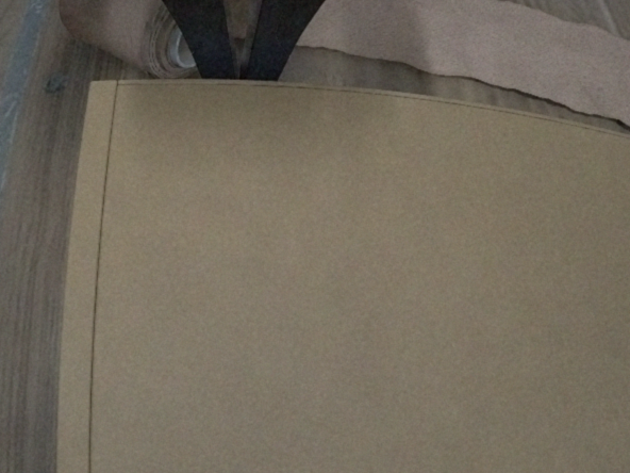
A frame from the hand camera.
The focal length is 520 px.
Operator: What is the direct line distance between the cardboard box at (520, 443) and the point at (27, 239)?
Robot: 23.0 centimeters
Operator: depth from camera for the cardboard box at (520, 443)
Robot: 11.3 centimeters
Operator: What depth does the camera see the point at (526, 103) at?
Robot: 24.7 centimeters
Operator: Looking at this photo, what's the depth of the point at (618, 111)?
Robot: 24.0 centimeters
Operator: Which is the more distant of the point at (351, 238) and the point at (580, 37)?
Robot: The point at (580, 37)
